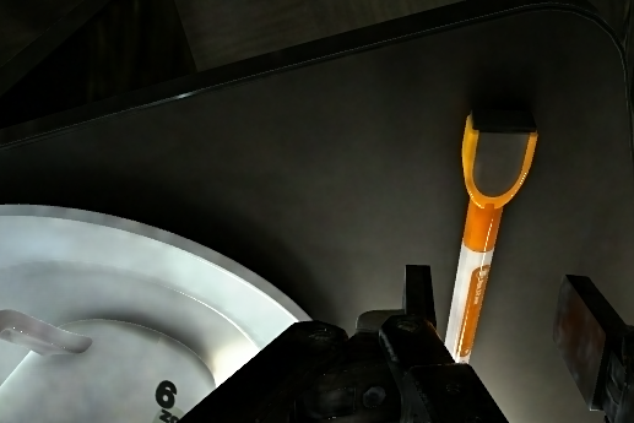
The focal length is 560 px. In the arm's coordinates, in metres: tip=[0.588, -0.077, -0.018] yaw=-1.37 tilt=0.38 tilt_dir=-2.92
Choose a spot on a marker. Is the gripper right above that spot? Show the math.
Marker: at (464, 307)
Spot straight below the gripper: (485, 261)
Error right in the picture ≈ -0.003 m
Error up in the picture ≈ -0.022 m
Picture right, in the arm's axes = (cos(yaw), sin(yaw)) = (cos(-1.37), sin(-1.37)) = (0.199, -0.980)
Picture up, in the arm's axes = (-sin(yaw), cos(yaw)) = (0.980, 0.199)
Move = error right × picture right + error up × picture up = -0.003 × (0.199, -0.980) + (-0.022) × (0.980, 0.199) = (-0.022, -0.001) m
Target = tip + move = (0.588, -0.077) + (-0.022, -0.001) = (0.566, -0.078) m
Distance to move = √((-0.022)² + (-0.001)²) = 0.022 m
Lined up (within 0.02 m)? 0.022 ≥ 0.02, so no
